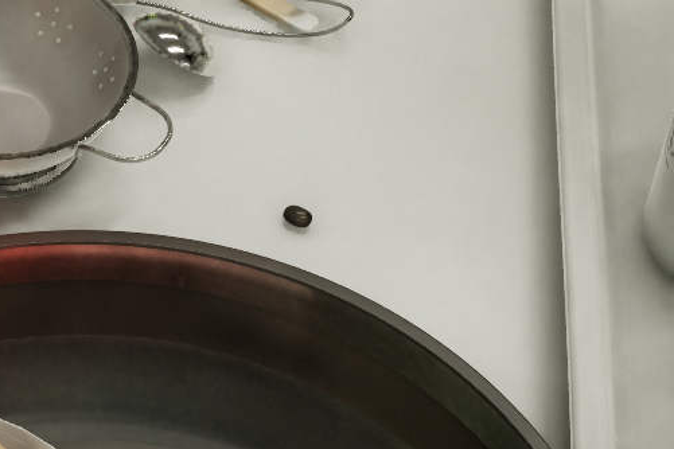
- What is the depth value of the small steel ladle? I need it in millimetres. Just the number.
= 871
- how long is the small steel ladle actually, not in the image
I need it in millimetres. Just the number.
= 34
